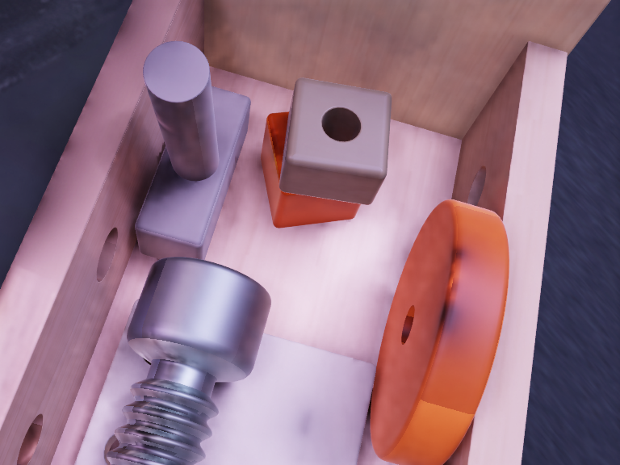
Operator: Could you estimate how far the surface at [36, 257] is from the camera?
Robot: 16.3 cm
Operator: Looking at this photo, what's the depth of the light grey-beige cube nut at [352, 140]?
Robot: 20.0 cm
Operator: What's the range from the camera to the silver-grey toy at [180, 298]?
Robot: 17.9 cm
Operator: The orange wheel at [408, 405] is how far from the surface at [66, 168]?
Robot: 10.0 cm
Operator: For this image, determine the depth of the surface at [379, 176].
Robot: 19.8 cm
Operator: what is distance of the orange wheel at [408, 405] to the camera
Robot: 16.7 cm
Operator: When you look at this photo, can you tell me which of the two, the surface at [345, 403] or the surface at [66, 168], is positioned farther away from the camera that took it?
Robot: the surface at [345, 403]
